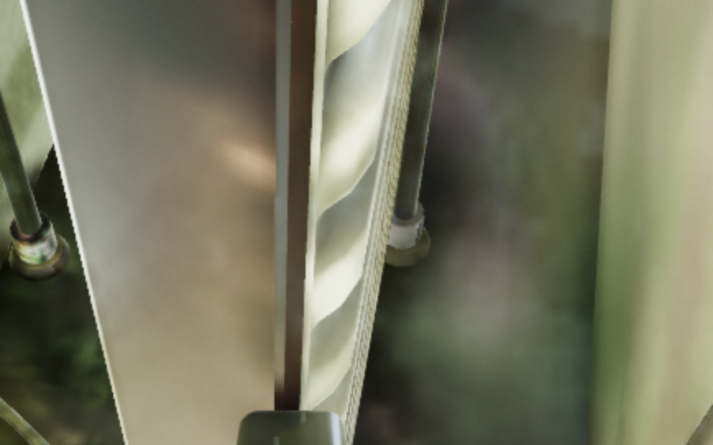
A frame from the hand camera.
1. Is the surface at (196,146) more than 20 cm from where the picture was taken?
No.
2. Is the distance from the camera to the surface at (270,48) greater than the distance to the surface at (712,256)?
No.
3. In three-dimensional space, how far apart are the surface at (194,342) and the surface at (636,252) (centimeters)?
~16.4 cm.
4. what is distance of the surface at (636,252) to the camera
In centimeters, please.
~27.2 cm.
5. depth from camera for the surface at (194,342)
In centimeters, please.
~13.1 cm.
